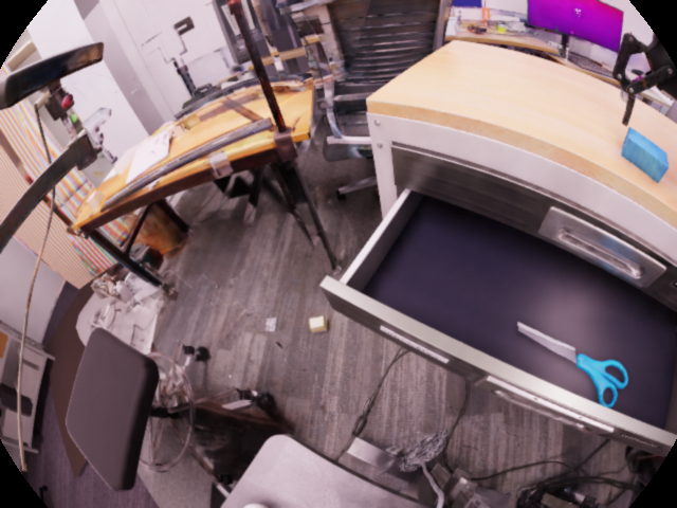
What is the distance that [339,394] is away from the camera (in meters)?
0.903

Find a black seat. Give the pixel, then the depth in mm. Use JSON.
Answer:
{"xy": [109, 419], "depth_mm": 455}

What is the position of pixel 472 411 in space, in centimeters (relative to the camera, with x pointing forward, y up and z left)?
(75.3, -56.3, -47.9)

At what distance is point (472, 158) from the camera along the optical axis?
0.898ft

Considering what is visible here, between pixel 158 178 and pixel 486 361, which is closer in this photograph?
pixel 486 361

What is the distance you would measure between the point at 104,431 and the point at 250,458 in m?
0.574

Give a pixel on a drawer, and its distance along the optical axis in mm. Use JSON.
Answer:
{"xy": [548, 223], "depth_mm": 255}

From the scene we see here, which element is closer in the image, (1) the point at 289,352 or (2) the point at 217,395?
(2) the point at 217,395

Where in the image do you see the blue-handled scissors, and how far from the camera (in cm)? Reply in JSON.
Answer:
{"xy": [600, 380], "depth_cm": 20.7}

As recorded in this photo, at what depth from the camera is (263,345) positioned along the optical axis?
1076 mm

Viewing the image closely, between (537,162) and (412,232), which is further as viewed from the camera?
(412,232)

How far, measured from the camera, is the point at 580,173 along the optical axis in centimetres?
18.8

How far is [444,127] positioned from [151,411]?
120.6cm

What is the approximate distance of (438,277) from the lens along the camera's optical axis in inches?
14.57

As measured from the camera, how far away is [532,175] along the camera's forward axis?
0.767 feet

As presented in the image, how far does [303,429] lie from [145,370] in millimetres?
602

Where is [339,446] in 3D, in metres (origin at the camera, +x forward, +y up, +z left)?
(0.786, -0.693, -0.002)

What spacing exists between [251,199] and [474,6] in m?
1.858

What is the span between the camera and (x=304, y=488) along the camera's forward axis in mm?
180

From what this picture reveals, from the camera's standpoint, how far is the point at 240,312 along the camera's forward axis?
1.194 m
